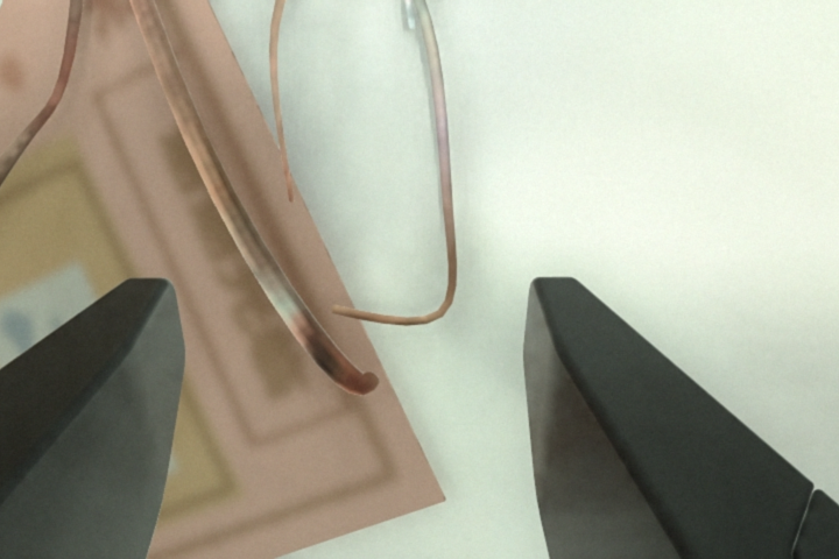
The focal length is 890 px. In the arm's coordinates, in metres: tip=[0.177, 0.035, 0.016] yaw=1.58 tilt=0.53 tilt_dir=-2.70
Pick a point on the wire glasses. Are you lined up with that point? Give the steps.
Wire glasses: at (301, 315)
Where the gripper would land: (442, 268)
Error right in the image: about -0.019 m
Error up in the image: about -0.006 m
Image right, in the arm's axes = (cos(yaw), sin(yaw)) = (cos(1.58), sin(1.58)) = (-0.009, 1.000)
Image up, in the arm's axes = (-sin(yaw), cos(yaw)) = (-1.000, -0.009)
Move = error right * image right + error up * image up = -0.019 * (-0.009, 1.000) + (-0.006) * (-1.000, -0.009) = (0.006, -0.019) m
Goal = tip + move = (0.177, 0.035) + (0.006, -0.019) = (0.183, 0.016) m
Distance to move = sqrt(0.006^2 + (-0.019)^2) = 0.01992 m
Lined up (within 0.02 m)? 0.01992 < 0.02, so yes
